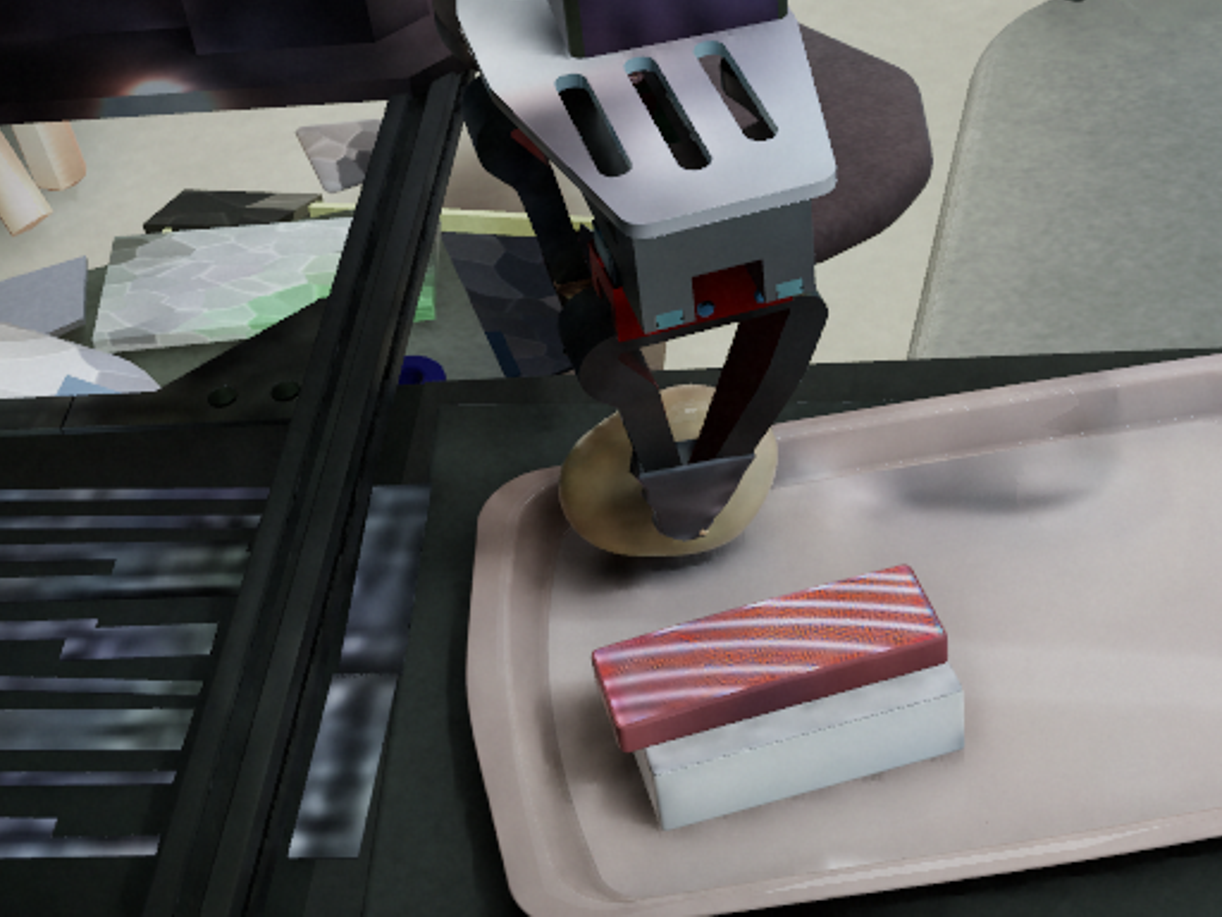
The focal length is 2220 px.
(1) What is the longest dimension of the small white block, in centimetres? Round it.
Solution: Approximately 7 cm.
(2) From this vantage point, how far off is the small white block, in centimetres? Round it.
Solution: That's 49 cm.
